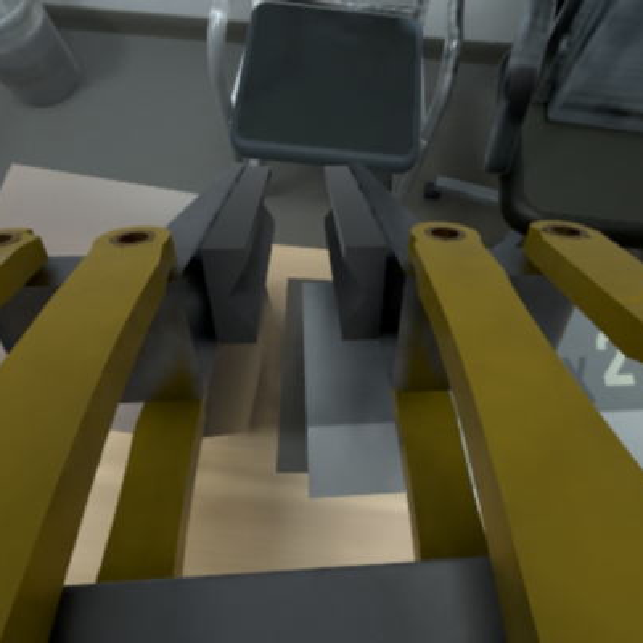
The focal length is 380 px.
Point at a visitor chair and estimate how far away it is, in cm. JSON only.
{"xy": [359, 73], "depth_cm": 88.4}
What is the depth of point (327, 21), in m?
0.919
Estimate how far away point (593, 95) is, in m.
0.728
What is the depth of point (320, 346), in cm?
12.5
